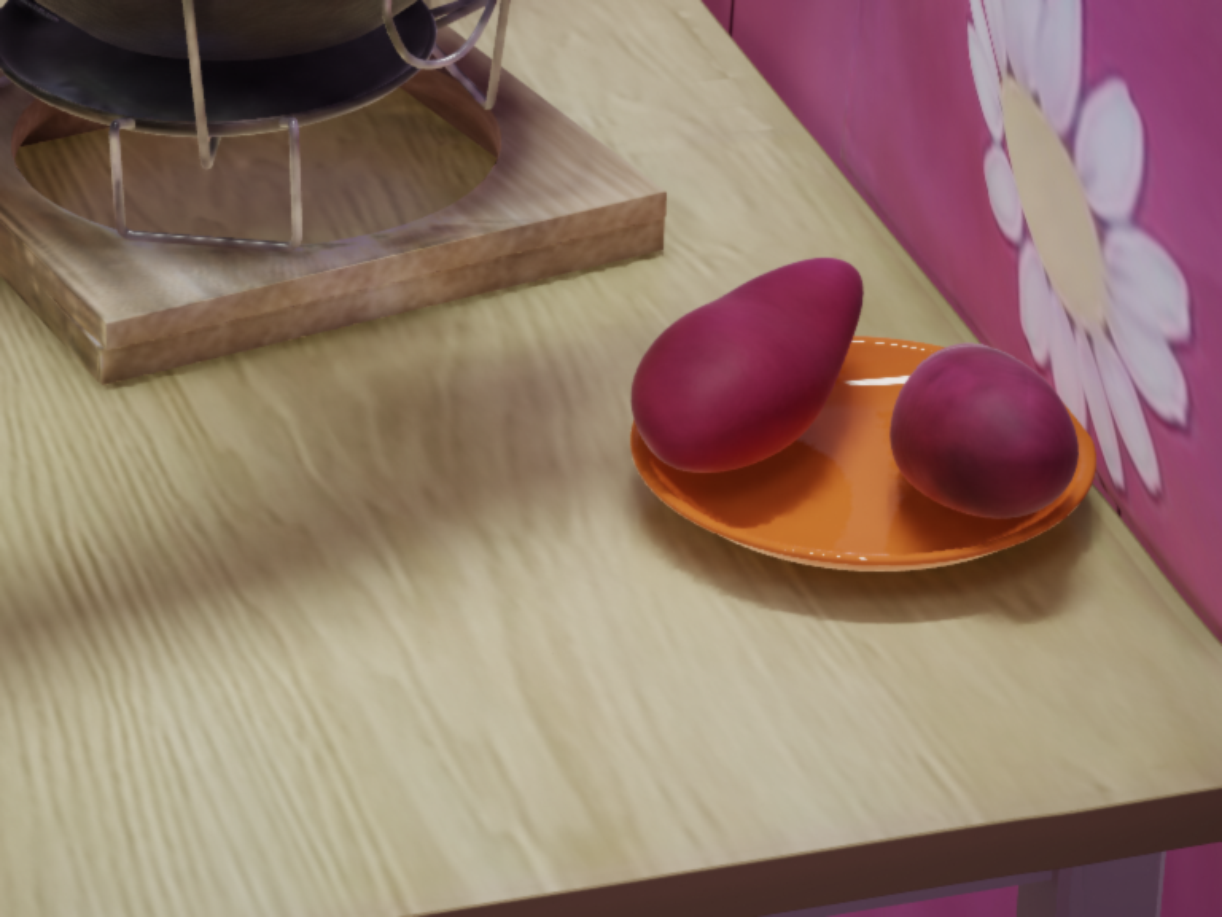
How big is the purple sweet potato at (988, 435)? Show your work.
Actual span ~ 6.5 cm
Endpoints: (900, 391), (1072, 477)
Span in pixels = sqrt((1072 - 900)**2 + (477 - 391)**2) = 192 px
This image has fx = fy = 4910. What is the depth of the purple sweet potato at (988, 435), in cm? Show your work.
Distance = focal length * actual span / span in pixels = 4910 * 6.5 / 192 = 166.2 cm
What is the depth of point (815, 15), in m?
1.88
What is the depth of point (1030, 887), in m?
1.55
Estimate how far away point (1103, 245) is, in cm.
154.0
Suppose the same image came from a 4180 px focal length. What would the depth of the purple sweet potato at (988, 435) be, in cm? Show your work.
Distance = focal length * actual span / span in pixels = 4180 * 6.5 / 192 = 141.5 cm
